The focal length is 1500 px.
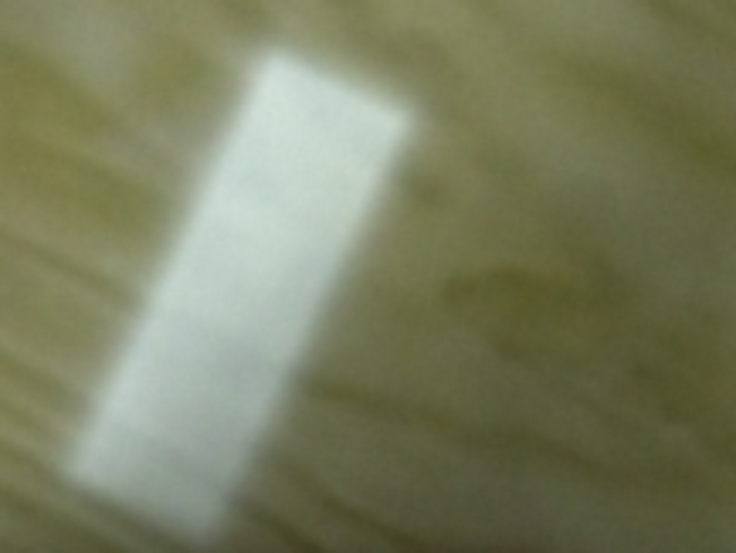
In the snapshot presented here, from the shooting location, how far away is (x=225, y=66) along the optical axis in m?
0.199

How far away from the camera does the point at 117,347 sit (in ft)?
0.659

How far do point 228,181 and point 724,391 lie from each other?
72 millimetres

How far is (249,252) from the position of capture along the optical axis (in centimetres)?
20.0

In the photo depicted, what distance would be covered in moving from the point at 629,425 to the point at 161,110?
0.247 ft

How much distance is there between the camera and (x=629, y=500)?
202 mm

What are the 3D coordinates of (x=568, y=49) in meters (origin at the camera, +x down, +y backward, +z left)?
(-0.030, -0.198, -0.027)

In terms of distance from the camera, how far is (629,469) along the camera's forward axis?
0.663ft

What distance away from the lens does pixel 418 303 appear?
0.658 ft

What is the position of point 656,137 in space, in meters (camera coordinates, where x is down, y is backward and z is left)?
(-0.019, -0.199, -0.039)

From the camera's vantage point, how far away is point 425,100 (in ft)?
0.652

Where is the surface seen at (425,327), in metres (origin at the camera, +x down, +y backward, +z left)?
(0.007, -0.201, -0.008)

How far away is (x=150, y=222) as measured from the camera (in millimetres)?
200

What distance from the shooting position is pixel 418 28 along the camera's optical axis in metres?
0.198
